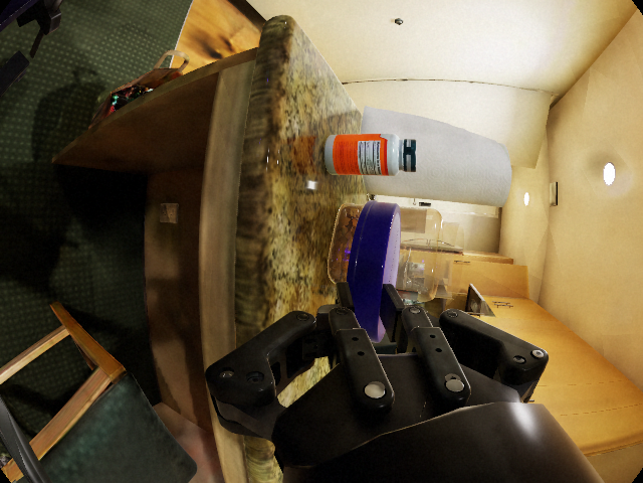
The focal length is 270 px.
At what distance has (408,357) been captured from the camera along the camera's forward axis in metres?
0.093

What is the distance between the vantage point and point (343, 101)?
1.163 ft

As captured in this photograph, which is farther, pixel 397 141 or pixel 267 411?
pixel 397 141

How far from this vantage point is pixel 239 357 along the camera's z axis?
0.086m

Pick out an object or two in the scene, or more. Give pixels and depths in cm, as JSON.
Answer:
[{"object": "wooden chair", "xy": [86, 428], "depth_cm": 28.4}]

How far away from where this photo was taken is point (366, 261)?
165 mm

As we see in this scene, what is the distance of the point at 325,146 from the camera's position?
0.989 feet

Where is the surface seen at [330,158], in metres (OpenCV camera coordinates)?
(0.010, -0.095, 0.302)

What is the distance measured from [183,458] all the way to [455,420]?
31.63 inches

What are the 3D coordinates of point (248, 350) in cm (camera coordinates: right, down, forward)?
(-2.7, 4.0, 9.1)

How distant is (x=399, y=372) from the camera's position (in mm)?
84

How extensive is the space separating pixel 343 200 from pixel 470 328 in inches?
11.94

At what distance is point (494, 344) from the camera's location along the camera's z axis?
0.093 metres

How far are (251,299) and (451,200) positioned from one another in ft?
1.401

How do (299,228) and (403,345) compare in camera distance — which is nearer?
(403,345)

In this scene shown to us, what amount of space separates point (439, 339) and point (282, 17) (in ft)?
0.940

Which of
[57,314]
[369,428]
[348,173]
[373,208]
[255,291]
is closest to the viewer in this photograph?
[369,428]

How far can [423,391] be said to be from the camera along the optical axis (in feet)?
0.241
